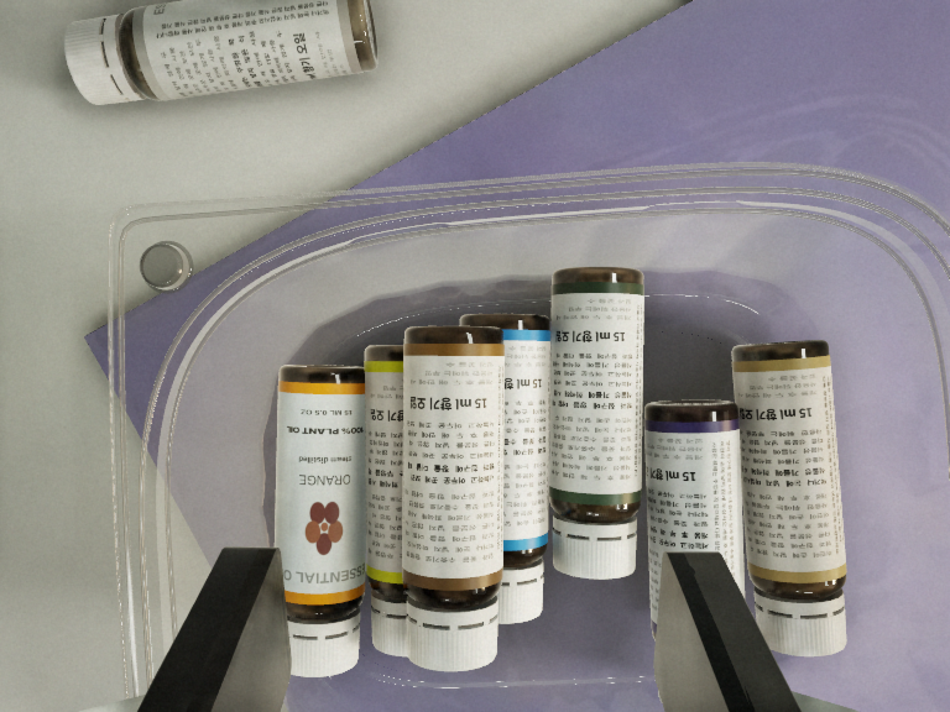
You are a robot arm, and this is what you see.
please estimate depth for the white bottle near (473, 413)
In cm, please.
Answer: 17.9 cm.
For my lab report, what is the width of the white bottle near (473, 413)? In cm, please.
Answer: 2.3 cm.
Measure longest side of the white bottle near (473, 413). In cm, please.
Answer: 6.3 cm.
